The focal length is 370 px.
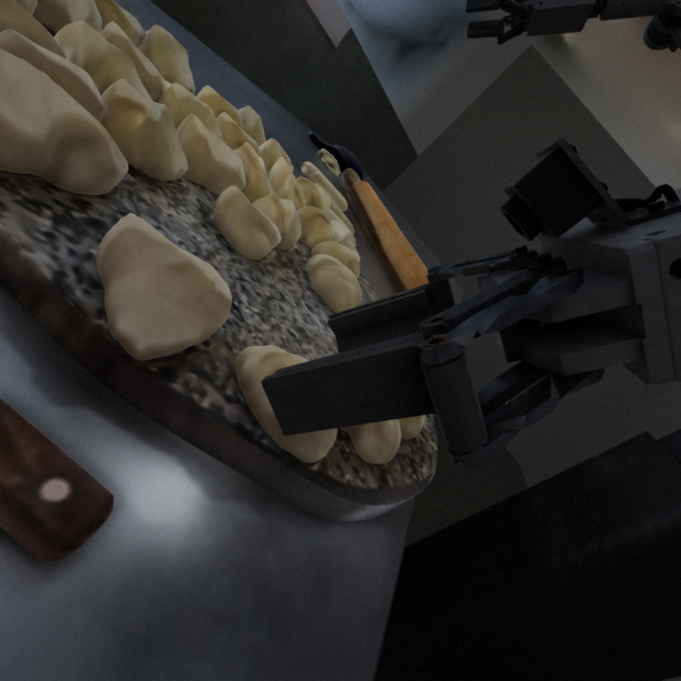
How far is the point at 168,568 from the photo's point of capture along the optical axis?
0.401ft

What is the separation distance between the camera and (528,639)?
0.359 metres

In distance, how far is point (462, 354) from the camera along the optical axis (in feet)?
0.289

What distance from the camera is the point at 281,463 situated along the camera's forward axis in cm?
16.4

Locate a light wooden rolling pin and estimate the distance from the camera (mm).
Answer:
[391,244], 707 mm

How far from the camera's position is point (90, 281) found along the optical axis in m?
0.148

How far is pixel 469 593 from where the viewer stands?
380 millimetres

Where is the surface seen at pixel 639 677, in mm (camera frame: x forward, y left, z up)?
(332, -270, -304)

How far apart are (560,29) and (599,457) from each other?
76.3 cm

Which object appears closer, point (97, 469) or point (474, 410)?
point (474, 410)

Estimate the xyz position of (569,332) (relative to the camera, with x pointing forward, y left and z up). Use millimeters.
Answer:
(119, -74, 2)

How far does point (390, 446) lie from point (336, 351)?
0.089 meters

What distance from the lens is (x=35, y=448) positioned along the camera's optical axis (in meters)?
0.105

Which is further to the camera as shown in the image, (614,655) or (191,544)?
(614,655)

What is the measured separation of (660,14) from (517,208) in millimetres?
865

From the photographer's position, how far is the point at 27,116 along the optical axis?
5.57 inches

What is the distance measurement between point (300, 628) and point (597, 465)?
401mm

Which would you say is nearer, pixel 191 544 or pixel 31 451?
pixel 31 451
